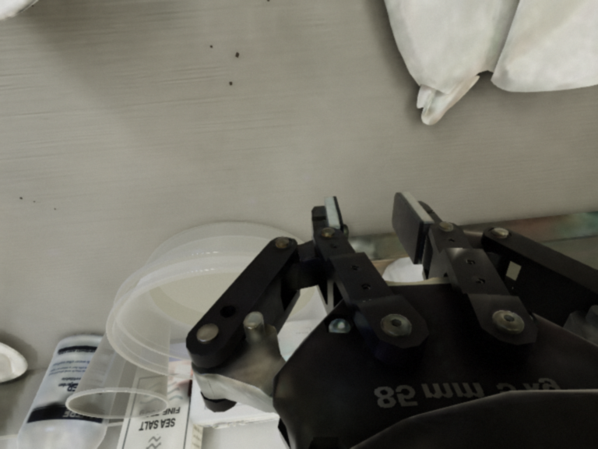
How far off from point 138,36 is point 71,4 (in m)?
0.04

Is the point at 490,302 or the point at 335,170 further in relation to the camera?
the point at 335,170

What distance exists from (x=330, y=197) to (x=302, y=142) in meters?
0.13

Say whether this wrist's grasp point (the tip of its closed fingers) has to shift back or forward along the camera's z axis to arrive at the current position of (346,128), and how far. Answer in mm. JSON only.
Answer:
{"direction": "forward", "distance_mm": 101}

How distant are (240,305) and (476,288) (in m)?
0.07

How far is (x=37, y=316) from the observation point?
433mm

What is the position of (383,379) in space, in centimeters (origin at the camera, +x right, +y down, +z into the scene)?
(1.9, 3.5, 7.0)

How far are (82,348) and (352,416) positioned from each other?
53.4cm

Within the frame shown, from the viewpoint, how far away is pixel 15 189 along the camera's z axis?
0.932ft

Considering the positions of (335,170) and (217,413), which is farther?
(217,413)

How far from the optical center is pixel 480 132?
0.944 ft

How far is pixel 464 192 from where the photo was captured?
1.118ft

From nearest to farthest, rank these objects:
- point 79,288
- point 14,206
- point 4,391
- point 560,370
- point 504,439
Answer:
point 504,439
point 560,370
point 14,206
point 79,288
point 4,391

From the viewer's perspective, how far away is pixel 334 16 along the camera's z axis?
0.692 feet

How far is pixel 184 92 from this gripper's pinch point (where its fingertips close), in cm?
16.6

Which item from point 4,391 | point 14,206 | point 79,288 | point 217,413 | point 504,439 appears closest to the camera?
point 504,439

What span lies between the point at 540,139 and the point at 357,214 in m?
0.19

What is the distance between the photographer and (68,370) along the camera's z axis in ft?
1.44

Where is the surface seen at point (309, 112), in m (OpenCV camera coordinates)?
(0.009, -0.092, 0.258)

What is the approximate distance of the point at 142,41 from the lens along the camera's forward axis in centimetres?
21.1

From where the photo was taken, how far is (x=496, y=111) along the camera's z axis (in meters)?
0.27

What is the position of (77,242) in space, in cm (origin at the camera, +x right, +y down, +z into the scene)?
(-24.0, 2.0, 34.0)

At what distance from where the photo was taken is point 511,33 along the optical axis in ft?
0.67

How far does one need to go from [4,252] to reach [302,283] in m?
0.39

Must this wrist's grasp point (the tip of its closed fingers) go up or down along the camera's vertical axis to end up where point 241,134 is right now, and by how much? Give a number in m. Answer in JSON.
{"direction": "up", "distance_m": 0.068}

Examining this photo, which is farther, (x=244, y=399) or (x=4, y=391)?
(x=4, y=391)

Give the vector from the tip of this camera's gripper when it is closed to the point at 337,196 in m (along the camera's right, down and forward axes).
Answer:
(0.004, -0.021, 0.157)
